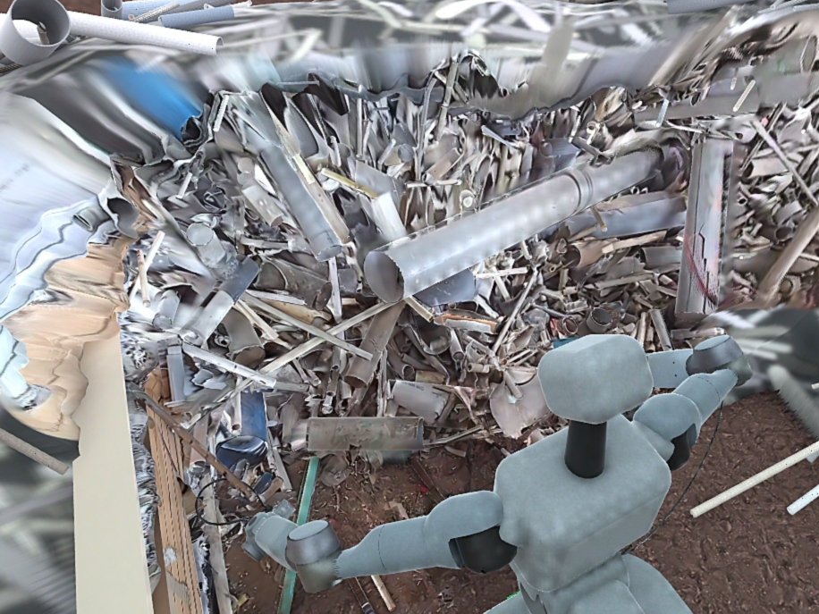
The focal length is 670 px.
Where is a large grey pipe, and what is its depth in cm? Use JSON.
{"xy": [594, 179], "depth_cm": 252.8}
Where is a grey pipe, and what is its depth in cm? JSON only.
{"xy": [284, 170], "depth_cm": 221.0}
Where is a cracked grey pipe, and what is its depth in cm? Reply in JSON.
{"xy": [696, 281], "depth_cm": 247.8}
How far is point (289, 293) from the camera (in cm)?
215.4
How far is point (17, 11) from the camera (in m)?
2.218
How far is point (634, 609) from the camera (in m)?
1.350
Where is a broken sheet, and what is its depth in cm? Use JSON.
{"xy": [531, 407], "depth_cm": 219.0}
